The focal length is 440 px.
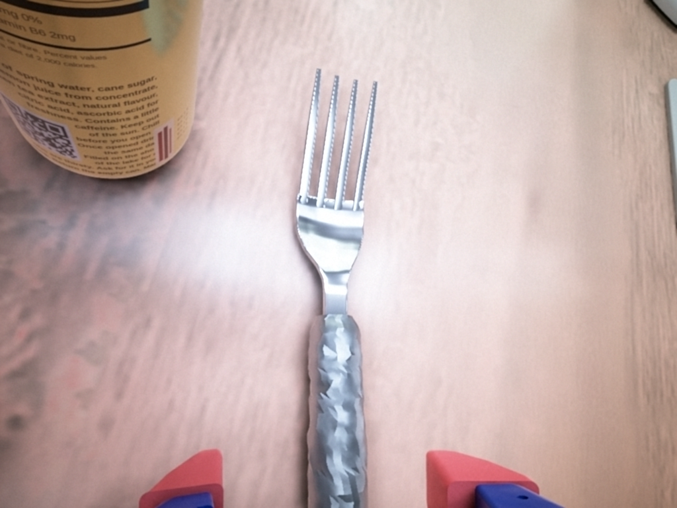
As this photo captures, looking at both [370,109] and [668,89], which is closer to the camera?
[370,109]

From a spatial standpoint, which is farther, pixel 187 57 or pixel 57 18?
pixel 187 57

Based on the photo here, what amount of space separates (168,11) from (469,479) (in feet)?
0.329

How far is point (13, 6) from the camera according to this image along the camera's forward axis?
0.073 metres

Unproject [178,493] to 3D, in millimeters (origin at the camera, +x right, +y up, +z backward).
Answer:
(-27, -41, -76)

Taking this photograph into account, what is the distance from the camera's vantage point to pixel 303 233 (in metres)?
0.158

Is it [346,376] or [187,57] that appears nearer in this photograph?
[187,57]

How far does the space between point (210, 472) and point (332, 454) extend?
0.057 meters

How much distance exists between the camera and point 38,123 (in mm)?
109

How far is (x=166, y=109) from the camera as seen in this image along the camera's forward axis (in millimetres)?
116

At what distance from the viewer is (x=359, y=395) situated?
141 mm

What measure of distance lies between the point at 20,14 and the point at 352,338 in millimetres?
114

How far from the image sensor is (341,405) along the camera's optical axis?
0.137 metres

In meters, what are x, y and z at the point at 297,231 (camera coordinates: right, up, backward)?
(-0.015, 0.008, -0.157)

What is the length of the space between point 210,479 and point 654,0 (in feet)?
1.194

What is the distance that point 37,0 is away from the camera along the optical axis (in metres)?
0.072

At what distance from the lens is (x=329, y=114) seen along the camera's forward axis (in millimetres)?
158
